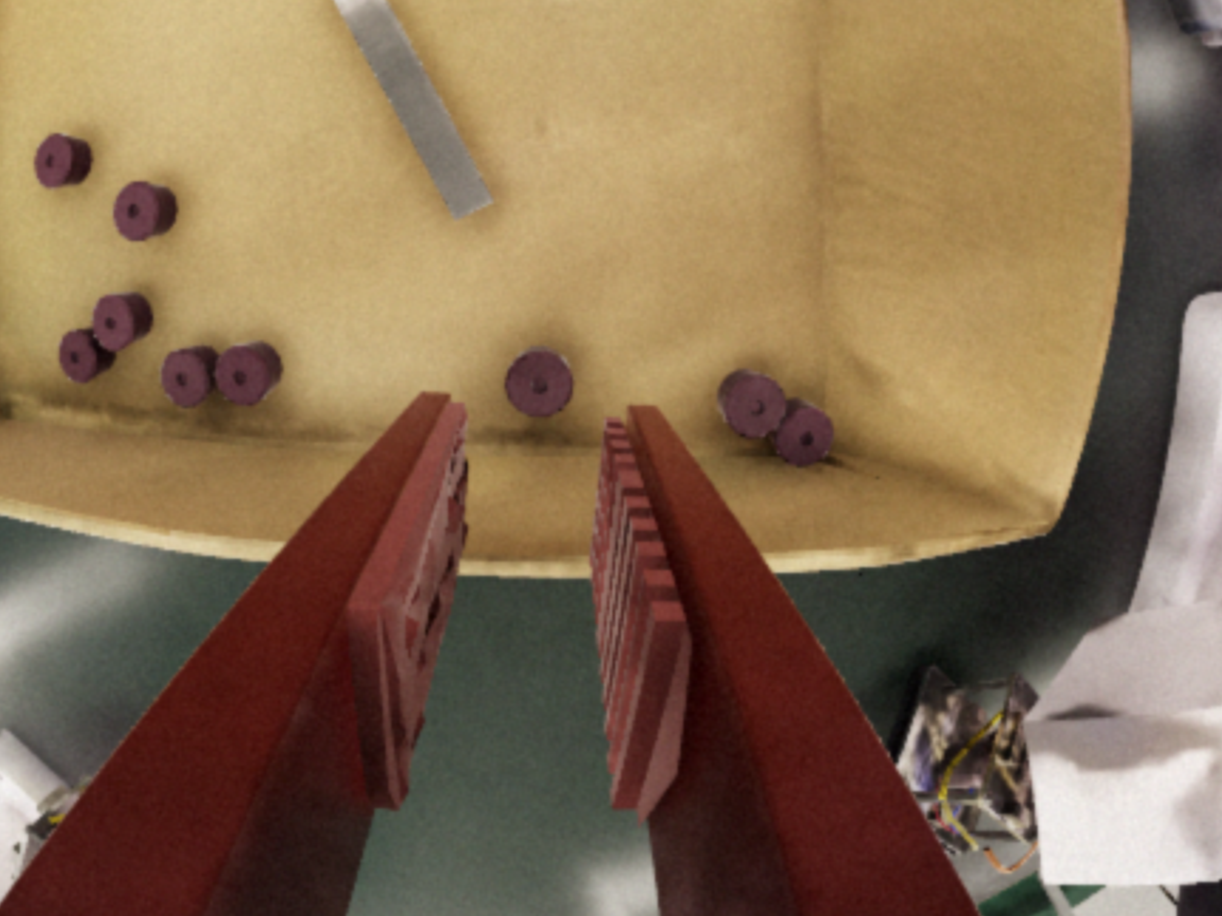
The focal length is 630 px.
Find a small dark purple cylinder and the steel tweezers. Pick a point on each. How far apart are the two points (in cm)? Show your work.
Small dark purple cylinder: pixel (531, 389), depth ≈ 11.8 cm
Steel tweezers: pixel (370, 26), depth ≈ 10.5 cm
Difference across the image ≈ 7.8 cm
Depth difference = 11.8 − 10.5 = 1.3 cm
Distance = √(difference across the image² + depth difference²) = √(7.8² + 1.3²) = 7.9 cm
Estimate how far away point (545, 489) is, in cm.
11.6
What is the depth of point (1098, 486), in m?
0.132
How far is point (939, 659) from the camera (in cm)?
15.0
